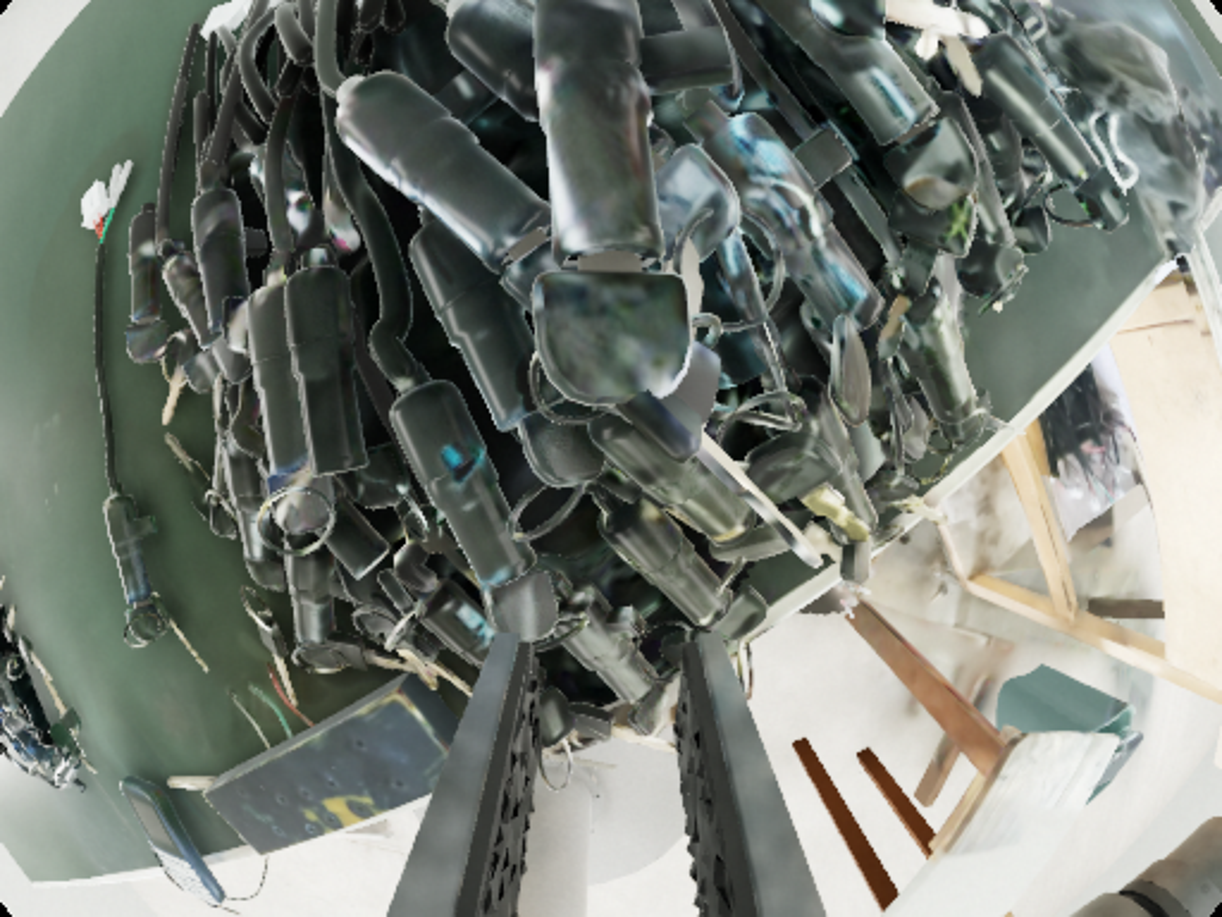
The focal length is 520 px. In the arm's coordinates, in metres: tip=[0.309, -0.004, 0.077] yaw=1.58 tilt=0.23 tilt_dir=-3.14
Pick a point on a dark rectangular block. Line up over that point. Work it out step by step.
Dark rectangular block: at (390, 743)
Spot straight below the gripper: (609, 555)
Gap right in the image ≈ -0.093 m
Gap up in the image ≈ -0.087 m
Image right, in the arm's axes = (cos(yaw), sin(yaw)) = (cos(1.58), sin(1.58)) = (-0.009, 1.000)
Image up, in the arm's axes = (-sin(yaw), cos(yaw)) = (-1.000, -0.009)
Move = gap right × image right + gap up × image up = -0.093 × (-0.009, 1.000) + (-0.087) × (-1.000, -0.009) = (0.088, -0.092) m
Goal = tip + move = (0.309, -0.004) + (0.088, -0.092) = (0.397, -0.096) m
Length of the move = √(0.088² + (-0.092)²) = 0.127 m
Already lined up (within 0.02 m)? 0.127 ≥ 0.02, so no
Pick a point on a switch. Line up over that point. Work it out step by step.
Switch: at (951, 402)
Spot straight below the gripper: (609, 555)
Gap right in the image ≈ 0.110 m
Gap up in the image ≈ 0.053 m
Image right, in the arm's axes = (cos(yaw), sin(yaw)) = (cos(1.58), sin(1.58)) = (-0.009, 1.000)
Image up, in the arm's axes = (-sin(yaw), cos(yaw)) = (-1.000, -0.009)
Move = gap right × image right + gap up × image up = 0.110 × (-0.009, 1.000) + 0.053 × (-1.000, -0.009) = (-0.054, 0.110) m
Goal = tip + move = (0.309, -0.004) + (-0.054, 0.110) = (0.255, 0.106) m
Length of the move = √((-0.054)² + 0.110²) = 0.123 m
Already lined up (within 0.02 m)? 0.123 ≥ 0.02, so no
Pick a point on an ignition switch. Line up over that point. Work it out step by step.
Ignition switch: at (433, 137)
Spot straight below the gripper: (609, 555)
Gap right in the image ≈ -0.036 m
Gap up in the image ≈ 0.104 m
Image right, in the arm's axes = (cos(yaw), sin(yaw)) = (cos(1.58), sin(1.58)) = (-0.009, 1.000)
Image up, in the arm's axes = (-sin(yaw), cos(yaw)) = (-1.000, -0.009)
Move = gap right × image right + gap up × image up = -0.036 × (-0.009, 1.000) + 0.104 × (-1.000, -0.009) = (-0.104, -0.037) m
Goal = tip + move = (0.309, -0.004) + (-0.104, -0.037) = (0.205, -0.041) m
Length of the move = √((-0.104)² + (-0.037)²) = 0.110 m
Already lined up (within 0.02 m)? 0.110 ≥ 0.02, so no
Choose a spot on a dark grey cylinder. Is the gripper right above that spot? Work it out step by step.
Dark grey cylinder: at (612, 115)
Spot straight below the gripper: (609, 555)
Gap right in the image ≈ 0.000 m
Gap up in the image ≈ 0.091 m
Image right, in the arm's axes = (cos(yaw), sin(yaw)) = (cos(1.58), sin(1.58)) = (-0.009, 1.000)
Image up, in the arm's axes = (-sin(yaw), cos(yaw)) = (-1.000, -0.009)
Move = gap right × image right + gap up × image up = 0.000 × (-0.009, 1.000) + 0.091 × (-1.000, -0.009) = (-0.091, -0.001) m
Goal = tip + move = (0.309, -0.004) + (-0.091, -0.001) = (0.218, -0.005) m
Length of the move = √((-0.091)² + (-0.001)²) = 0.091 m
Lined up (within 0.02 m)? 0.091 ≥ 0.02, so no
